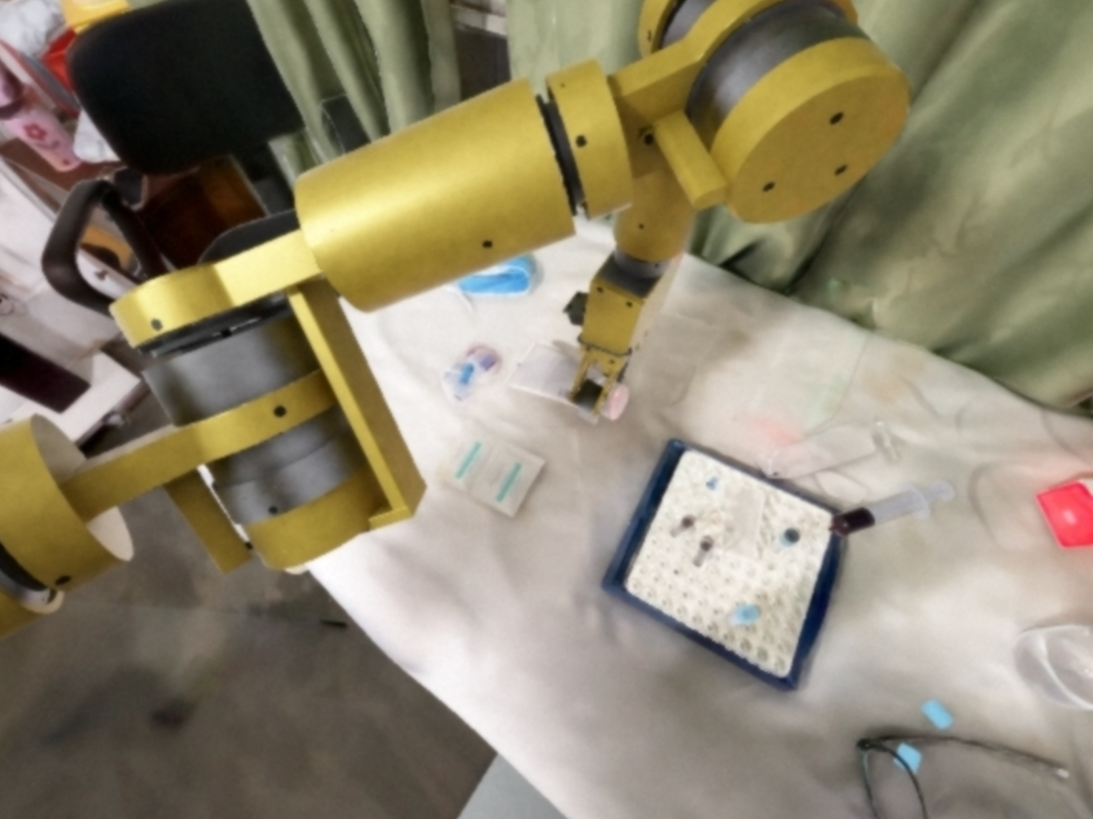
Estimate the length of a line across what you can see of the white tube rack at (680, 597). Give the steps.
Real size: about 16.7 cm
Opposite edges: (703, 635), (769, 486)
Size in pixels = sqrt((769 - 703)^2 + (635 - 486)^2) = 163 px
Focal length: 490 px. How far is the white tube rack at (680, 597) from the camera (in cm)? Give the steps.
Depth = focal length * real size / size in pixels = 490 * 16.7 / 163 = 50.2 cm
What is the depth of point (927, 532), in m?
0.50
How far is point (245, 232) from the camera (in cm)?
106.0
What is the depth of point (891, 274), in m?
0.56
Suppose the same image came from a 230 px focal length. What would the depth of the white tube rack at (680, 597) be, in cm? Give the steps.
Depth = focal length * real size / size in pixels = 230 * 16.7 / 163 = 23.6 cm
